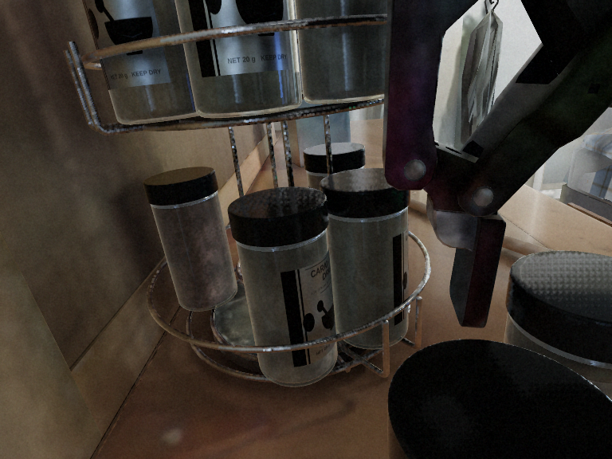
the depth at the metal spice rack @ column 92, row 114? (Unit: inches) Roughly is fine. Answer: Approximately 6 inches.
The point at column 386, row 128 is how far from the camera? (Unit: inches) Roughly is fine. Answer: It's about 4 inches away.
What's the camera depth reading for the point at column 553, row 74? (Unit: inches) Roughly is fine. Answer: The depth is 4 inches.
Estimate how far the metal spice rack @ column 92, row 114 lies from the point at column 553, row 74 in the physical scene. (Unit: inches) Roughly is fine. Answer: Roughly 6 inches in a straight line.
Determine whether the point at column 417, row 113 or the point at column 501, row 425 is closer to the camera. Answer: The closer one is the point at column 501, row 425.
